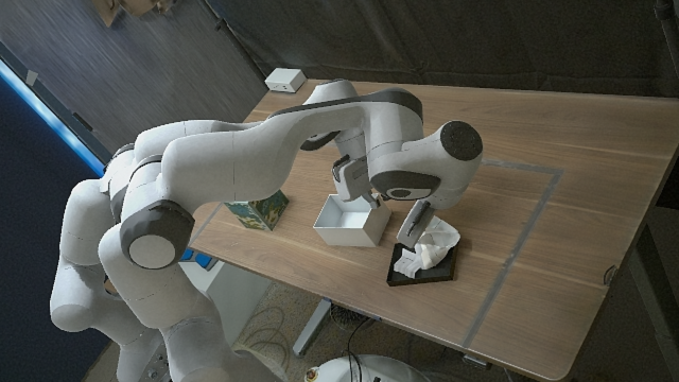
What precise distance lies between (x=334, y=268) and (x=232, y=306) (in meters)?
1.40

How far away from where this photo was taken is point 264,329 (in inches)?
122.17

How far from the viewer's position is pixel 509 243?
5.247ft

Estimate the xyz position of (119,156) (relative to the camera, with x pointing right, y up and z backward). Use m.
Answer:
(-0.481, 0.075, -1.569)

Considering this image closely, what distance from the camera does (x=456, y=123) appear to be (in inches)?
43.51

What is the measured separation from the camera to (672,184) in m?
1.92

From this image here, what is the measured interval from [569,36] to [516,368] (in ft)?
2.56

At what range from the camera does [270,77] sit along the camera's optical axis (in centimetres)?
256.9

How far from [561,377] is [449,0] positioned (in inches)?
37.61

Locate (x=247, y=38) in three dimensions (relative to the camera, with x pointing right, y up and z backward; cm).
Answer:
(-32.6, 54.1, -255.6)

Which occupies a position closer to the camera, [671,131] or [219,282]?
[671,131]

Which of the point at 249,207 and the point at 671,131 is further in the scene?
the point at 249,207

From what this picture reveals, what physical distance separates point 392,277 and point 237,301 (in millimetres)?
1564

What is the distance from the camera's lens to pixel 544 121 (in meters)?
1.80

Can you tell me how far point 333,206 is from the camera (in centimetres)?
191.8

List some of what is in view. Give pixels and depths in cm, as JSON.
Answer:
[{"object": "white tissue", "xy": [444, 239], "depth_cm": 167.6}, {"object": "white power outlet box", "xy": [289, 82], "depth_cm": 247.8}]

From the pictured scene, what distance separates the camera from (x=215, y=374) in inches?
49.40

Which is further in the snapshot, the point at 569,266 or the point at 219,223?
the point at 219,223
